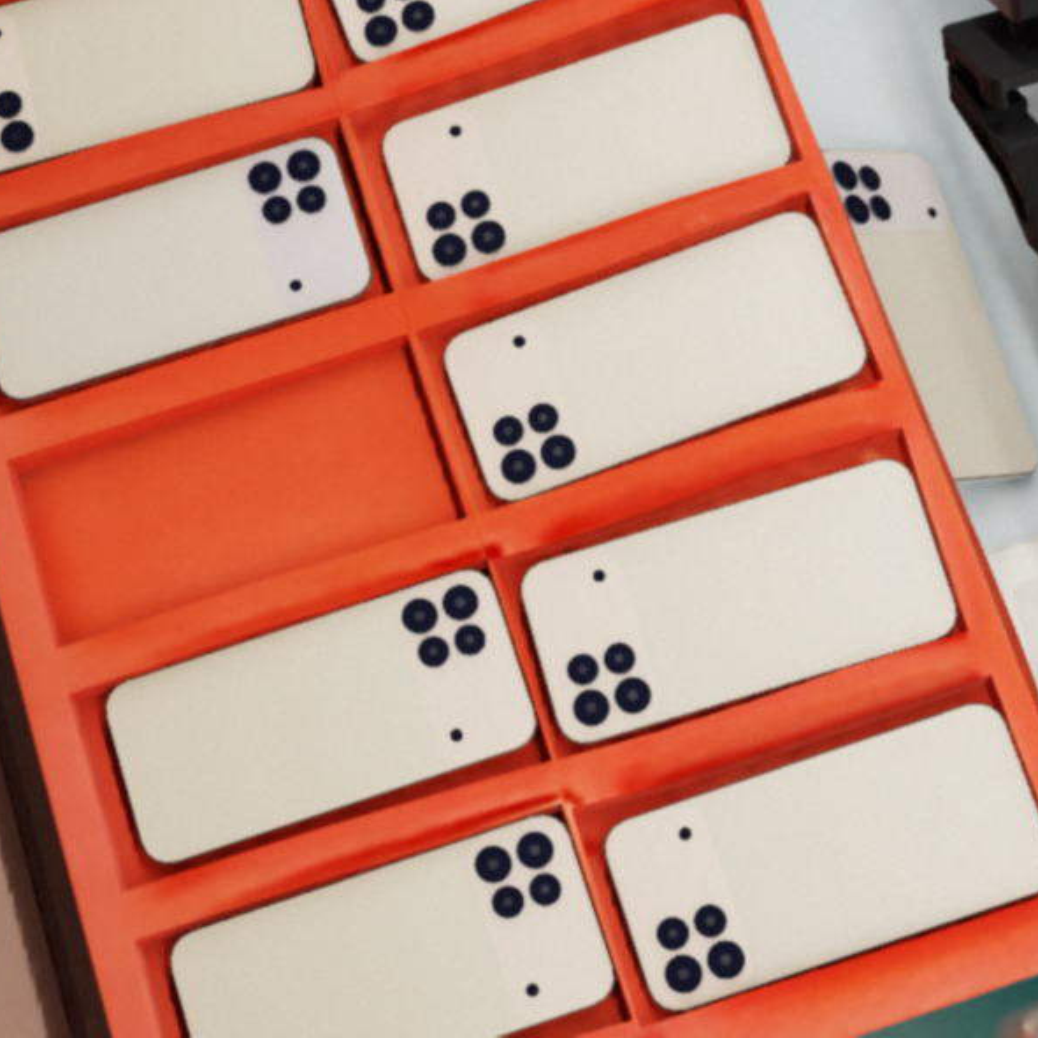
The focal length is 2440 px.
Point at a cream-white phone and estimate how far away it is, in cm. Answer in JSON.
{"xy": [515, 401], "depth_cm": 102.2}
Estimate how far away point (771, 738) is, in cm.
97.2
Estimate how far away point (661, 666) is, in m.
0.988
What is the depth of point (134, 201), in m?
1.060
